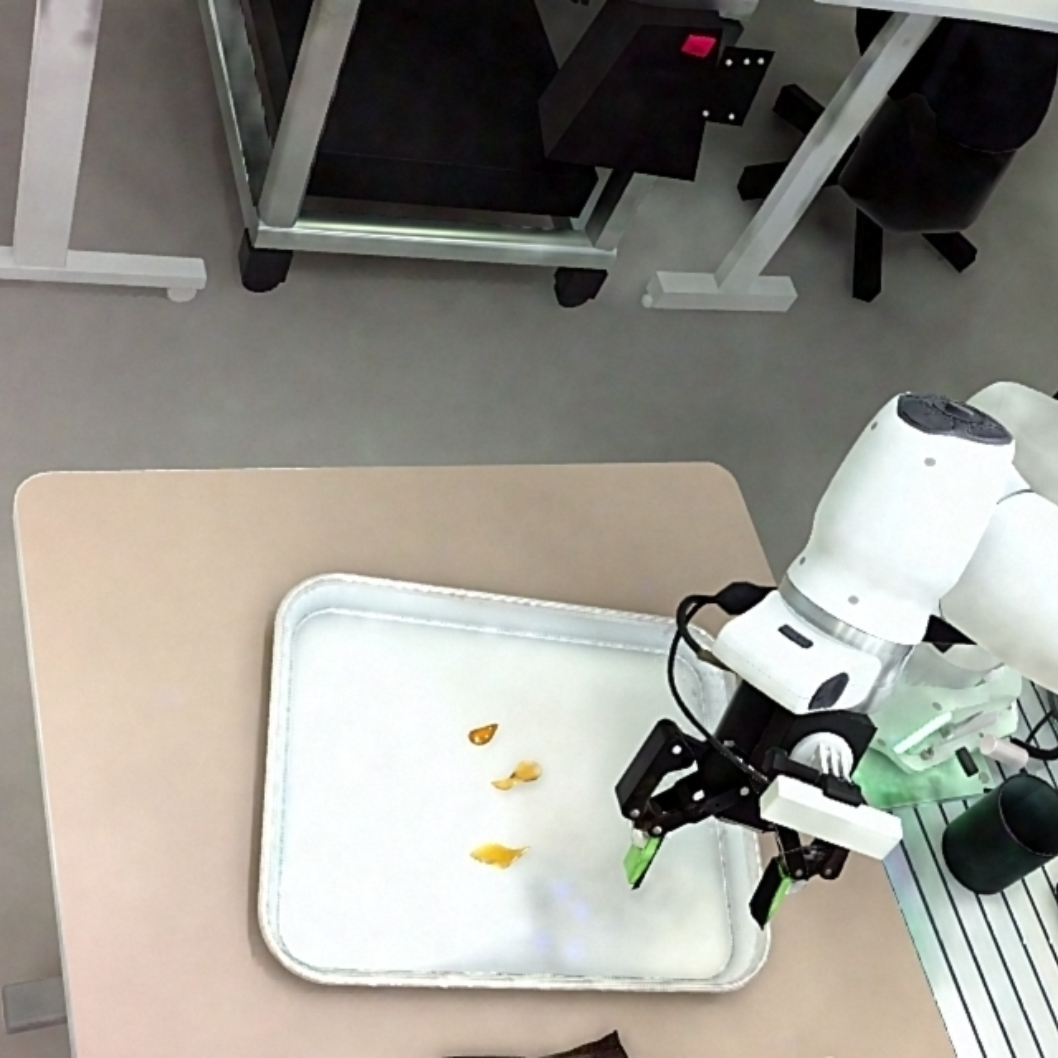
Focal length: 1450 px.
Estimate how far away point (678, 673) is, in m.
1.16
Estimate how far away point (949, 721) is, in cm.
135.9
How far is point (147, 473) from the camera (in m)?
1.07
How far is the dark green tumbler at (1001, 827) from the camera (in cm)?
125.4
